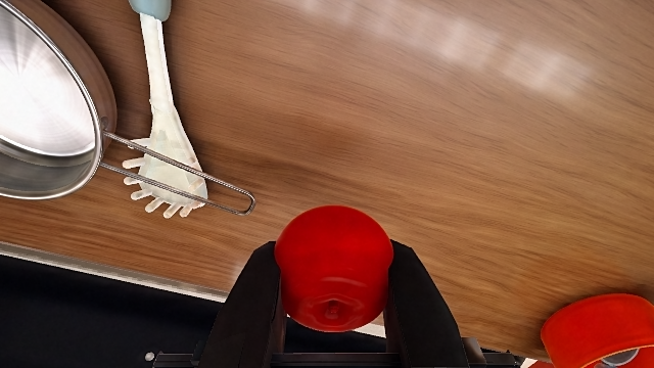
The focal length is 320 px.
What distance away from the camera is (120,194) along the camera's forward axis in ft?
0.604

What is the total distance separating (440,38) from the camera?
0.134 m

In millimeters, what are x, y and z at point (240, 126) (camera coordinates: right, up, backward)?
(-43, 29, -159)

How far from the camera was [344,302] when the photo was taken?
0.100 m

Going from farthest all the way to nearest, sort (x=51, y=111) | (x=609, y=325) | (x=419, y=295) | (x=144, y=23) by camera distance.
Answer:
(x=609, y=325) → (x=51, y=111) → (x=144, y=23) → (x=419, y=295)

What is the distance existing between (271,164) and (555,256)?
0.193 metres

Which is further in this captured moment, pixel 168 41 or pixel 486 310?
pixel 486 310

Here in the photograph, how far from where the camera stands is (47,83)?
0.478ft

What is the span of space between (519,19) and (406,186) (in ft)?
0.298

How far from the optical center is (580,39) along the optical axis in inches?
5.27

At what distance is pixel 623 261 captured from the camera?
210 mm

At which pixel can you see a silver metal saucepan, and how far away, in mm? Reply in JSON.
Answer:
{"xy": [47, 107], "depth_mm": 152}

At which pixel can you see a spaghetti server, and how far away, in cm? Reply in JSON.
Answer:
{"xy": [169, 137], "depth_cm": 15.0}

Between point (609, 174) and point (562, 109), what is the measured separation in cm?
5.5

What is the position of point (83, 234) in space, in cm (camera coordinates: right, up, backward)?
(-15.6, -3.2, -20.3)

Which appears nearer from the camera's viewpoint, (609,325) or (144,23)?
(144,23)

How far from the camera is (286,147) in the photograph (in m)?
0.165

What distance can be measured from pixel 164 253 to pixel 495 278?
8.99 inches

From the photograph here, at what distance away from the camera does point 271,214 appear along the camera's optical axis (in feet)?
0.626
